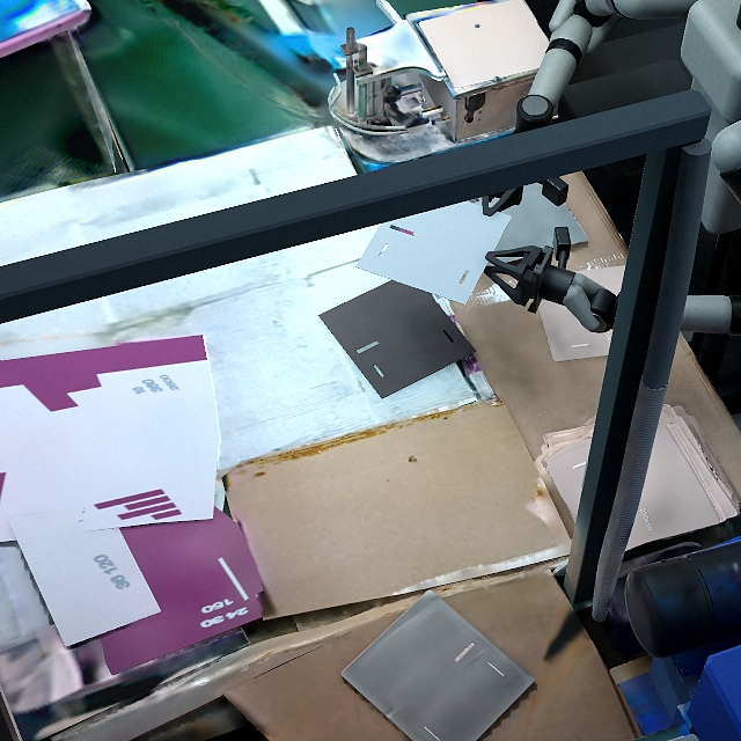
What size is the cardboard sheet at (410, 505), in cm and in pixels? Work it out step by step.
True size ≈ 48.1 cm
Edges: (247, 546), (539, 474)
Size in the image = √((539 - 247)² + (546 - 474)²) = 301 px
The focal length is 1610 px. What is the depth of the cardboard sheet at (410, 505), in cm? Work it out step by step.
Distance from the camera = focal length · true size / size in the image = 1610 · 48.1 / 301 = 257.3 cm
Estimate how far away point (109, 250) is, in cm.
151.9
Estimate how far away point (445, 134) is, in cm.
306.2
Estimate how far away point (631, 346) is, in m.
1.945
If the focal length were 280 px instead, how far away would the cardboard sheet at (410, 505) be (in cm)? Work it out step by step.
Distance from the camera = focal length · true size / size in the image = 280 · 48.1 / 301 = 44.7 cm
